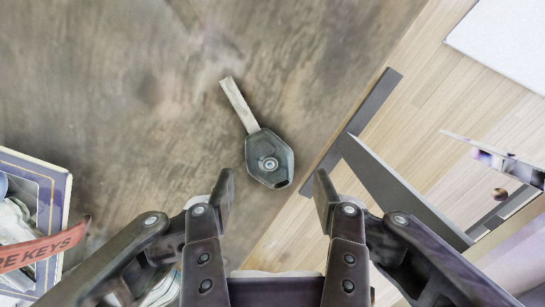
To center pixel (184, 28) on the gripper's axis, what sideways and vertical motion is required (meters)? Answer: Left by 0.054 meters, up by 0.089 meters
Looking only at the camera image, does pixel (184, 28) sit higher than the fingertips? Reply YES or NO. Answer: YES
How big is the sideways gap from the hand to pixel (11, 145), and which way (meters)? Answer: Left by 0.195 meters
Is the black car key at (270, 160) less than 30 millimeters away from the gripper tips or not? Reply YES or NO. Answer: YES
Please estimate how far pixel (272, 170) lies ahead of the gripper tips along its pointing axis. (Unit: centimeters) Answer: Approximately 1.1 centimeters
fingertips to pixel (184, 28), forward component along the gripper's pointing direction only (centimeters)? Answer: Approximately 2.3 centimeters
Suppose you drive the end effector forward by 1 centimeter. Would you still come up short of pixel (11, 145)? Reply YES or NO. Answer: YES
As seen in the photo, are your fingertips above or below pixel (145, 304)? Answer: Above
